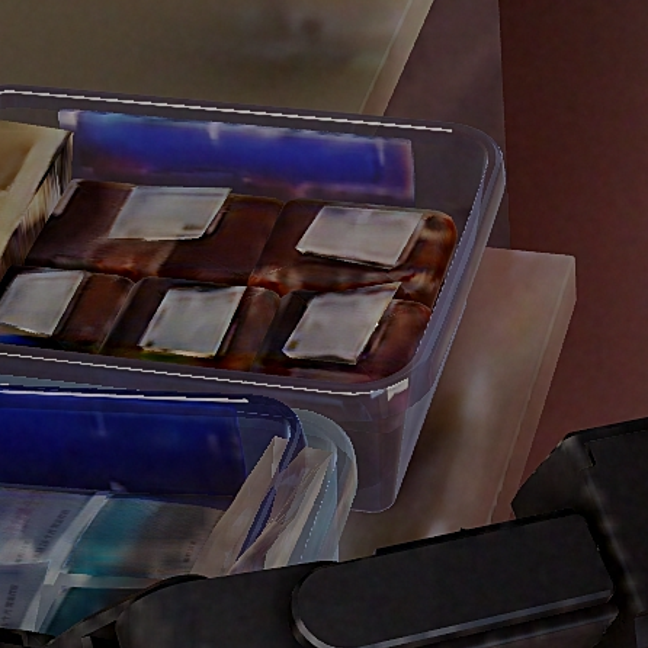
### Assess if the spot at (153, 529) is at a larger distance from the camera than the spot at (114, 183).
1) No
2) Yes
1)

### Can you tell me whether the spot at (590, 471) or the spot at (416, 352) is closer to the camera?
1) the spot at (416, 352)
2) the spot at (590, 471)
2)

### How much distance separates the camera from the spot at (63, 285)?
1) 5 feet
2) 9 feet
1)

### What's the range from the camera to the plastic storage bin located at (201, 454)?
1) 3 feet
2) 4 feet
2)

